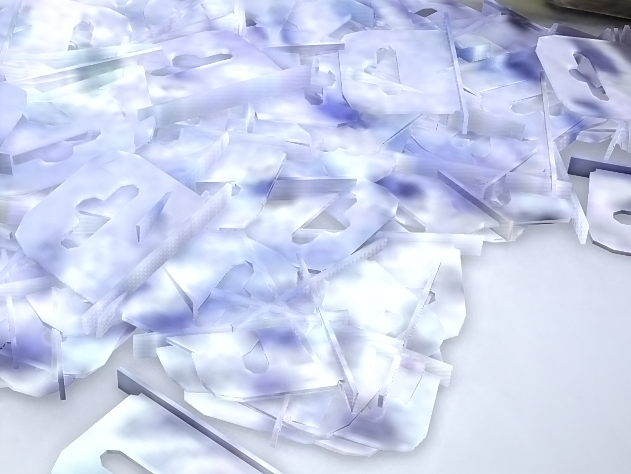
**Question:** I'd like the distance from the camera to the spot at 535,300. Use meters. A rough figure will do. Tell me briefly.
**Answer:** Roughly 0.41 meters from the viewpoint.

**Question:** Q: distance between the spot at 58,298 and the spot at 535,300? Use meters. A rough figure will do. Tell me briefly.
**Answer:** Estimated: 0.12 meters.

**Question:** Need the farther of the spot at 527,139 and the spot at 208,314 from the camera. Tell me briefly.
**Answer:** The spot at 527,139 is the farther one.

**Question:** Which one is deeper in the image, the spot at 483,2 or the spot at 58,298? Tell me briefly.
**Answer:** I think the spot at 483,2.

**Question:** Depth of the spot at 545,217 from the viewer? Use meters. A rough figure will do. Tell me briefly.
**Answer:** 0.42 meters.

**Question:** Range to the spot at 589,259? Use meters. A rough figure will do. Tell me briefly.
**Answer:** I'd say 0.42 meters.

**Question:** Checking: how far is the spot at 527,139 from the spot at 589,259? Use meters. A rough figure will do. Tell me briefly.
**Answer:** Around 0.04 meters, point to point.

